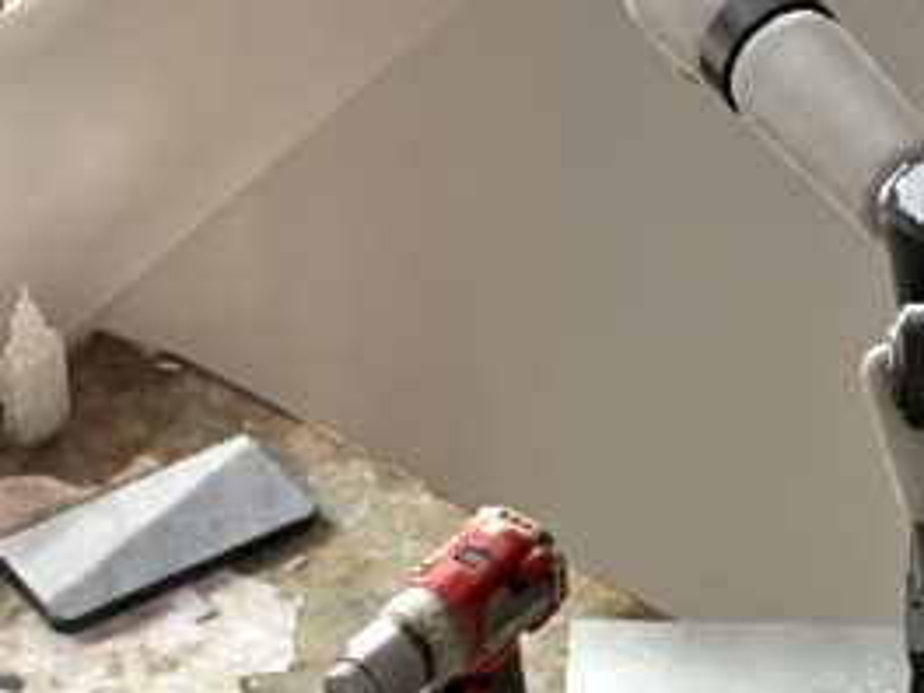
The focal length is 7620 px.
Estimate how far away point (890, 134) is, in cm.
343.8
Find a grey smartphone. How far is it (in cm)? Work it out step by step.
Position in the image: (113, 537)
Endpoints: (18, 594), (290, 474)
Span in the image = √((290 − 18)² + (594 − 474)²) = 297 px
Actual span ≈ 16.5 cm
Depth = focal length × actual span / span in the image = 7620 × 16.5 / 297 = 423.3 cm
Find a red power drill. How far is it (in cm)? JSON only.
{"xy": [512, 572], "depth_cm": 370.5}
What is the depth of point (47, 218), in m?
4.10
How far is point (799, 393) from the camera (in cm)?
491.2
